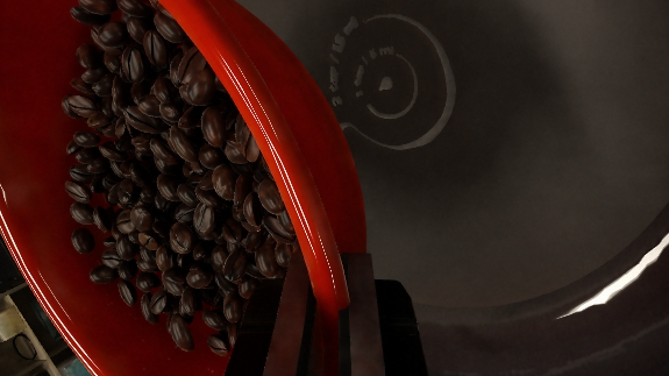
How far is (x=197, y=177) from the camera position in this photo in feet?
0.49

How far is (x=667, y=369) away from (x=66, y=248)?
0.22 m

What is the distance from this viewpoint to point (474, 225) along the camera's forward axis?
18.5cm

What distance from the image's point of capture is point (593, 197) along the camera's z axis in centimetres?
15.3

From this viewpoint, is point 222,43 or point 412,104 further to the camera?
point 412,104

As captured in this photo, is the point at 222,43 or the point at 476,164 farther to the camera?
the point at 476,164

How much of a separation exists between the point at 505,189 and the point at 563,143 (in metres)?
0.03

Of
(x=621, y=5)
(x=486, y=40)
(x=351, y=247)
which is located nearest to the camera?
(x=351, y=247)

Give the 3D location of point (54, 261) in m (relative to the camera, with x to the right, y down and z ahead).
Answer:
(-0.110, 0.029, 0.175)

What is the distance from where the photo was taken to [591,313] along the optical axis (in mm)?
166

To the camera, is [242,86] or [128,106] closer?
[242,86]

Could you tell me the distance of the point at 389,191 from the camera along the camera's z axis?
0.666 feet

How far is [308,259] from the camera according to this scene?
0.07 meters

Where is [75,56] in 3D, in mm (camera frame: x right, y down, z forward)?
(-91, -46, 154)

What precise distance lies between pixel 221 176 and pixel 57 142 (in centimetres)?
8.8

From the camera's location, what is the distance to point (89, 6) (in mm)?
119

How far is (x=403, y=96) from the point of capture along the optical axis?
0.18 meters

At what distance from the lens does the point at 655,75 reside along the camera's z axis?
5.11 inches

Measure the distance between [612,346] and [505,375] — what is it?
0.153 ft

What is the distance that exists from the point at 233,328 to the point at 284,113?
0.346 ft

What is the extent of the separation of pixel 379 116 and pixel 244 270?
0.09m

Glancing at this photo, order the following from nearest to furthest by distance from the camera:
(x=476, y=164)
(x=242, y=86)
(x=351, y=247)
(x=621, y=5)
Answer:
(x=242, y=86)
(x=351, y=247)
(x=621, y=5)
(x=476, y=164)

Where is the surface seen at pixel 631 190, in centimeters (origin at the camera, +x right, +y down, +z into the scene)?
(10.2, 0.1, 14.6)
